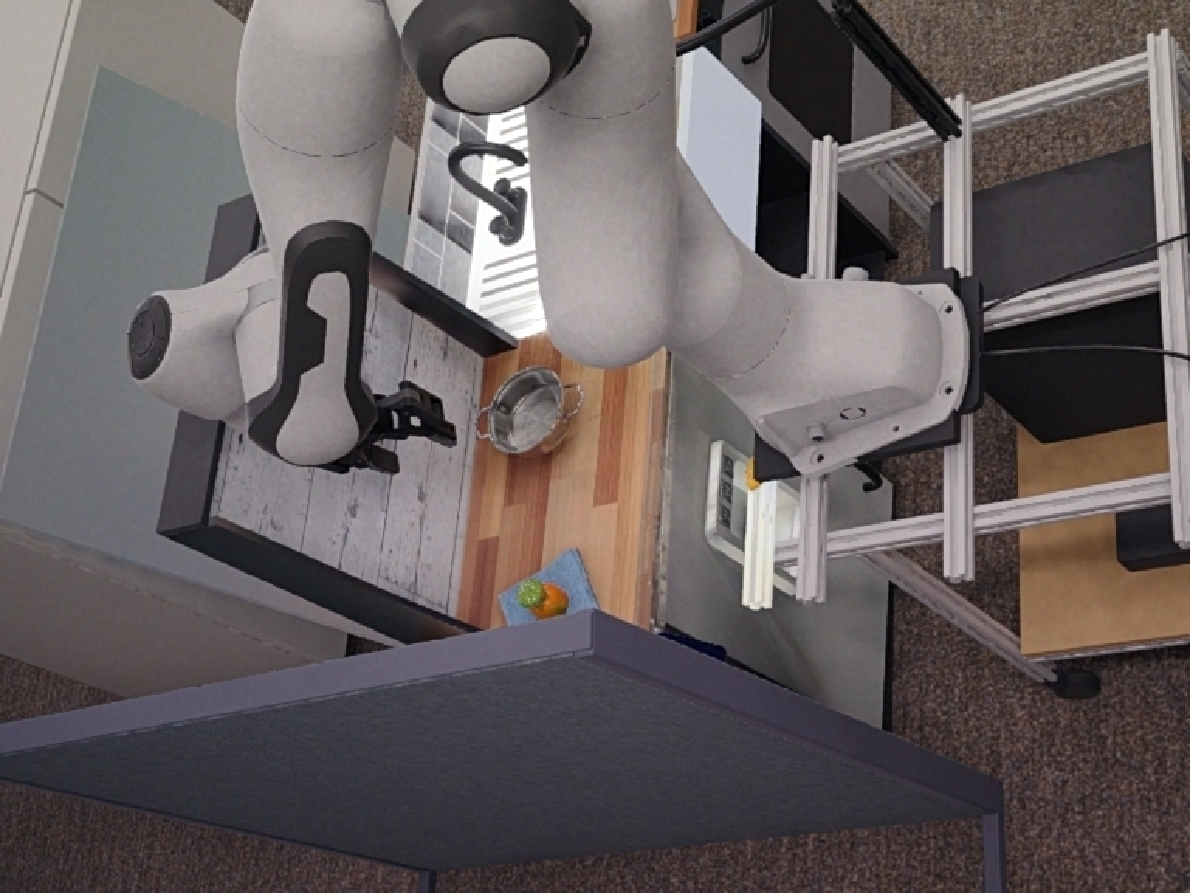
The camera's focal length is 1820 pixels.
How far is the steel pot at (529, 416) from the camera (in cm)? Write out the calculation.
Actual size ≈ 9.7 cm
Edge pixels: (505, 452), (553, 372)
Size in pixels = √((553 − 505)² + (452 − 372)²) = 93 px
Depth = focal length × actual size ÷ size in pixels = 1820 × 9.7 ÷ 93 = 189.8 cm
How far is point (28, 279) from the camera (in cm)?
231.6
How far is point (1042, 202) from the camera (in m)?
1.742
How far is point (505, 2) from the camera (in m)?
1.079
